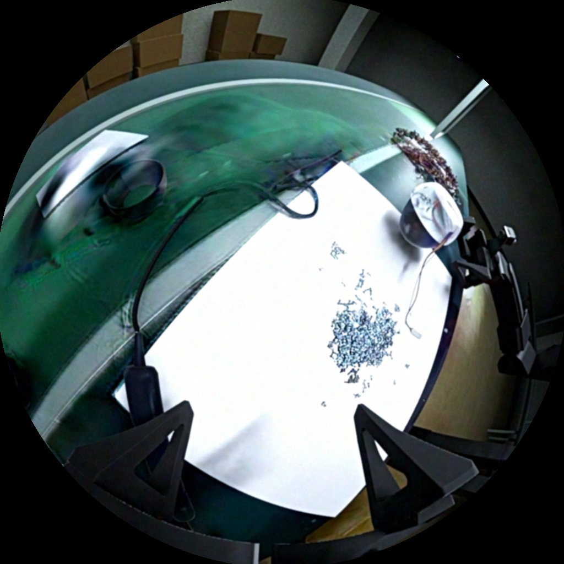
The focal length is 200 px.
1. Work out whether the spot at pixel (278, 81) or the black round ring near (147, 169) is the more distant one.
The spot at pixel (278, 81)
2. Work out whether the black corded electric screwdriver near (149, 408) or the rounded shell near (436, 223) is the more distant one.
The rounded shell
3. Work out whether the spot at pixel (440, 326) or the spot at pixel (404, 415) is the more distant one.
The spot at pixel (440, 326)
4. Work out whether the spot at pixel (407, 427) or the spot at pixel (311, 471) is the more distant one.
The spot at pixel (407, 427)
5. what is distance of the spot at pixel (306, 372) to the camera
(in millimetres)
191 millimetres
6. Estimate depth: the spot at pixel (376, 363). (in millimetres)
217 millimetres
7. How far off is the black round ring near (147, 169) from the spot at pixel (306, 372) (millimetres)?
329 millimetres
